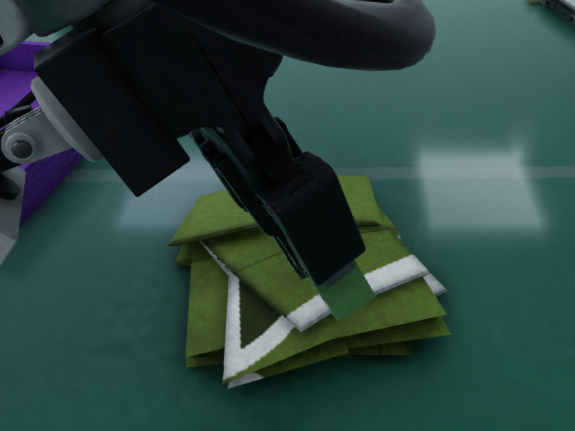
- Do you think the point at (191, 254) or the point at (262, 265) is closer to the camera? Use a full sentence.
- Of the point at (191, 254) and the point at (262, 265), the one in front from the camera's view is the point at (262, 265).
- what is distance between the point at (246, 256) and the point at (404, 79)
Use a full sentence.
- The Euclidean distance from the point at (246, 256) to the point at (404, 79) measures 13 inches.
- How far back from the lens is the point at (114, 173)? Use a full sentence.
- The camera sees the point at (114, 173) at a depth of 21 inches.
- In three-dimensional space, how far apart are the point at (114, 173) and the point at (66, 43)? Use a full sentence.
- The point at (114, 173) and the point at (66, 43) are 13 inches apart.
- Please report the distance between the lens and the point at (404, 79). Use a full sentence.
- The distance from the camera to the point at (404, 79) is 24 inches.
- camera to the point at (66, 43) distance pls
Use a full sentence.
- Measured from the camera, the point at (66, 43) is 8 inches away.
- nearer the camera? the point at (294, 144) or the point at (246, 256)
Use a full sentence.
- Checking the point at (294, 144) against the point at (246, 256), the one with less depth is the point at (294, 144).
